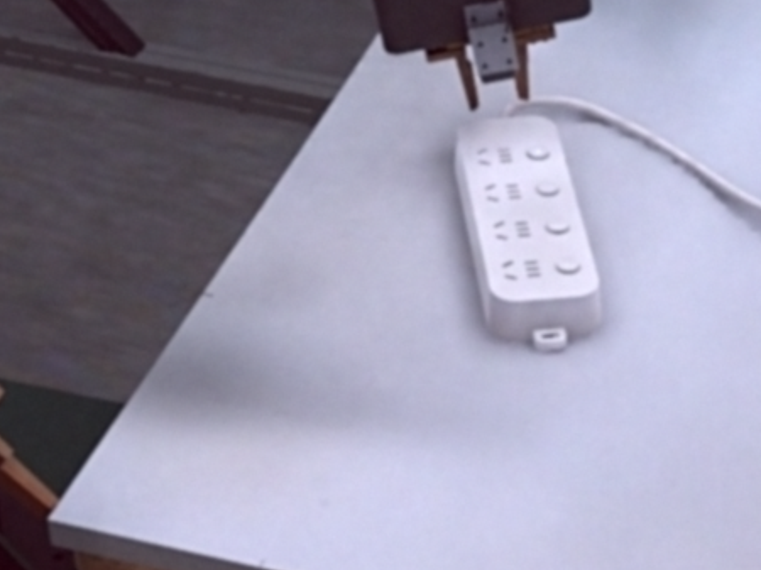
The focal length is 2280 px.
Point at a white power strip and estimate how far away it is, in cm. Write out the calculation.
Position in the image: (535, 283)
Opposite edges: (470, 243), (581, 220)
Size in pixels = √((581 - 470)² + (243 - 220)²) = 113 px
Actual size ≈ 7.2 cm
Distance from the camera = focal length × actual size / size in pixels = 2280 × 7.2 / 113 = 145.3 cm
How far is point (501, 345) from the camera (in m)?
1.385
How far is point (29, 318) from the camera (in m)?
2.554
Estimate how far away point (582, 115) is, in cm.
160.0
